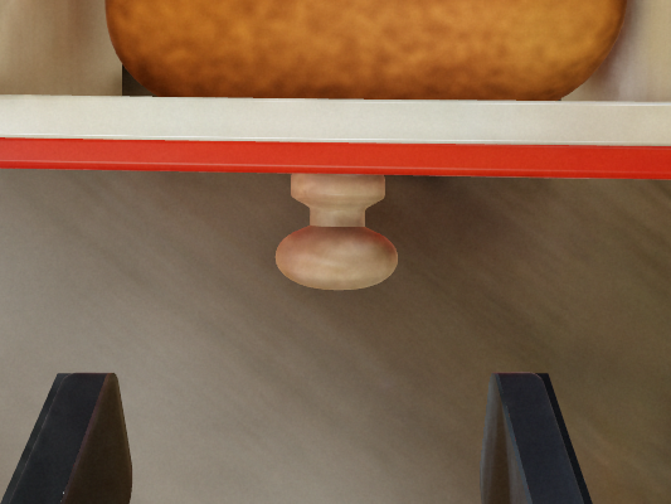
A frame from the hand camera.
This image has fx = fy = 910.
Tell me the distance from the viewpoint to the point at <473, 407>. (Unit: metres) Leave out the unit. 0.228
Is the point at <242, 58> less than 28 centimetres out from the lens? Yes
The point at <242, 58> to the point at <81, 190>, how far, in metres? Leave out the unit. 0.081
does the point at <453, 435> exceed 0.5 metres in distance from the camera No
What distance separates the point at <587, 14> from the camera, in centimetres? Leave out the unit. 15.3
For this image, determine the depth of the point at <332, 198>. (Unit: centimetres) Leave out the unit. 16.4
